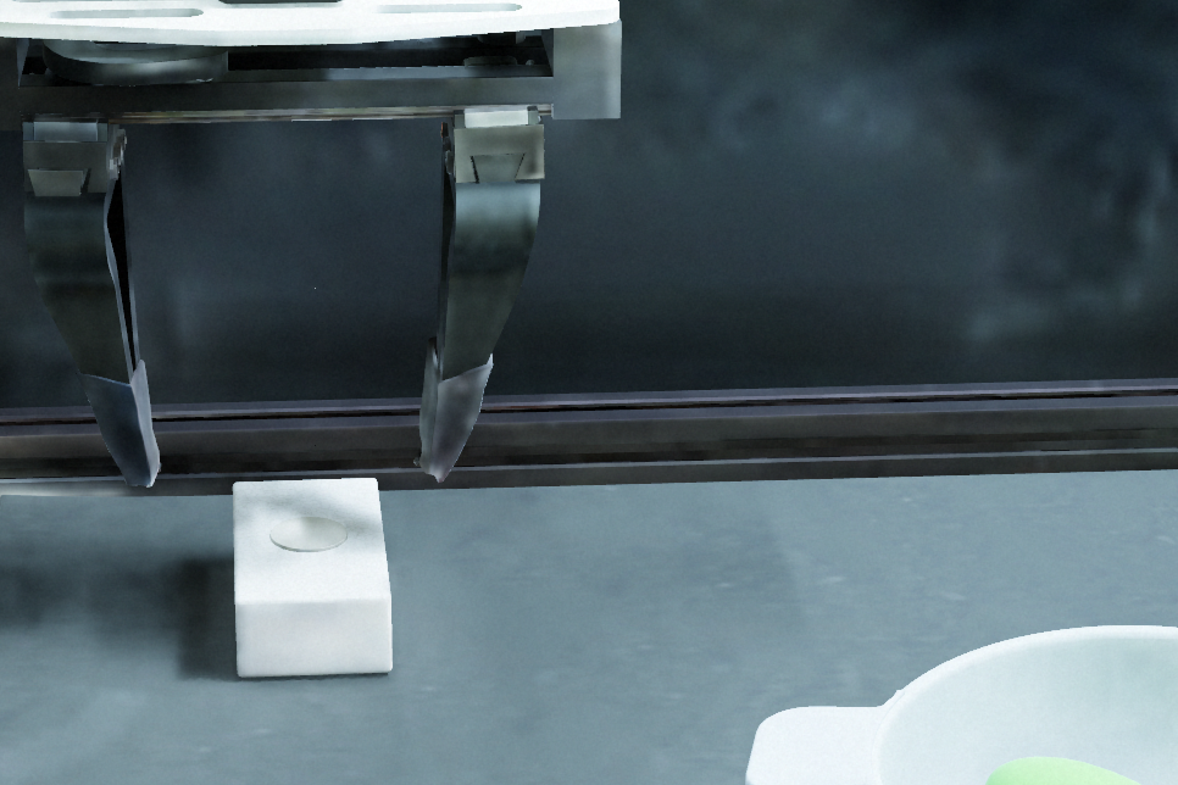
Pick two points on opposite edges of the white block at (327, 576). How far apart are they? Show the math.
Physical span ≈ 3.6 cm
Edge pixels: (234, 579), (387, 575)
Span in pixels = √((387 - 234)² + (579 - 575)²) = 153 px
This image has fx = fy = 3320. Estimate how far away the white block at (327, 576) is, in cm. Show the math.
Distance from the camera = focal length · physical span / span in pixels = 3320 · 3.6 / 153 = 78.1 cm
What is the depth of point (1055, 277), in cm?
89.0
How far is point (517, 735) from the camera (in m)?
0.75
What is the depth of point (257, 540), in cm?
80.0
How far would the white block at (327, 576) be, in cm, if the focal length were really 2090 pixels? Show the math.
Distance from the camera = focal length · physical span / span in pixels = 2090 · 3.6 / 153 = 49.2 cm
